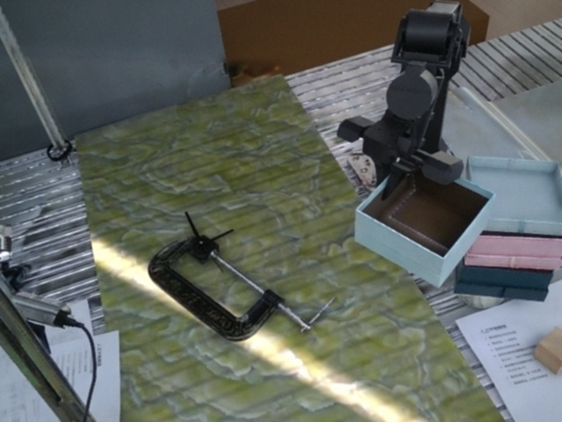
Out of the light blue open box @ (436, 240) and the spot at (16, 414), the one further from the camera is the spot at (16, 414).
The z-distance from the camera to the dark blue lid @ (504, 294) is 103 cm.
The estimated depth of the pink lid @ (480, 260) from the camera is 99 cm.
